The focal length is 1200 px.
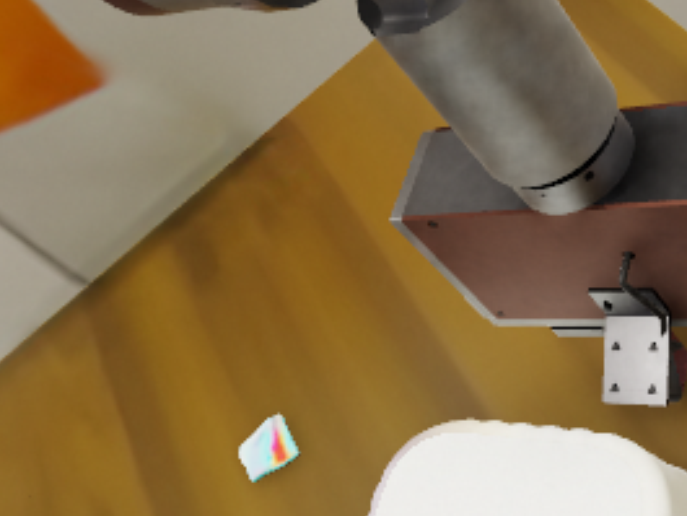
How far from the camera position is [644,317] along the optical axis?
45.1 centimetres

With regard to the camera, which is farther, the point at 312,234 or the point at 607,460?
the point at 312,234

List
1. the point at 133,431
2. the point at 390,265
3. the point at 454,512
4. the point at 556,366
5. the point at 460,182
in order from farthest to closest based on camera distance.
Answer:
the point at 133,431 → the point at 390,265 → the point at 556,366 → the point at 454,512 → the point at 460,182

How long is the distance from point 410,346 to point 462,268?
222 mm

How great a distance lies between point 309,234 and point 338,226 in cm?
2.3

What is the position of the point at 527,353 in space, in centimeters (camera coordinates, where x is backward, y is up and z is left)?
(-63.8, -5.2, -9.9)

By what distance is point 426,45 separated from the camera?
34.7cm

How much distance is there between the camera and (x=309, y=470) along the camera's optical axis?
685 mm

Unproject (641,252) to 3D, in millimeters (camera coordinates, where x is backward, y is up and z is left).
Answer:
(-416, 2, -105)

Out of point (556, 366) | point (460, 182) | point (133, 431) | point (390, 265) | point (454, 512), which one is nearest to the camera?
point (460, 182)

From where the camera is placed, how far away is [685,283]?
0.425 m

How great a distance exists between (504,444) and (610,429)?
0.252 feet

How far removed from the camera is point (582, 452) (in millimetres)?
509

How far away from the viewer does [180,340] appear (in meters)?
0.813

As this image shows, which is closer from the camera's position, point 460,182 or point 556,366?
point 460,182

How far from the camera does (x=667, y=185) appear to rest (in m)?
0.389

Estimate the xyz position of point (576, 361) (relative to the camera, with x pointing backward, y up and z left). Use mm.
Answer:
(-617, -54, -121)

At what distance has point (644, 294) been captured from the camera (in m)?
0.438

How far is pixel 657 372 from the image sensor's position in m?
0.445

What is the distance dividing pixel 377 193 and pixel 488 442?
0.894 feet

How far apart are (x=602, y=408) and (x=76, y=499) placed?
0.364m

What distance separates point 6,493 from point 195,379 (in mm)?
159

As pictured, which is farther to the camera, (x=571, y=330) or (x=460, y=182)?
(x=571, y=330)
